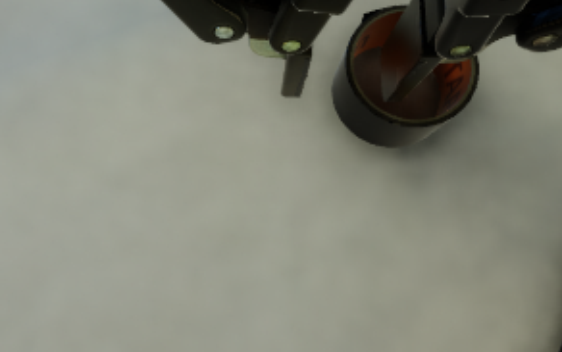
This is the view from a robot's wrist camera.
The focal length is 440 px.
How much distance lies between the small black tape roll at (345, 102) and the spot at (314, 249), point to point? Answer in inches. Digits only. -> 2.3
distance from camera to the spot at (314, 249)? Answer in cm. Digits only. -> 17.8
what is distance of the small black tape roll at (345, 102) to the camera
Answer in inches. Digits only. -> 6.9
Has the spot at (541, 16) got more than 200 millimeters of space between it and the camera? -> No.
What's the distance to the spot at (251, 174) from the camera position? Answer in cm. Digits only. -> 18.2
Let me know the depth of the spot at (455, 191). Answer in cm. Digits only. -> 18.7
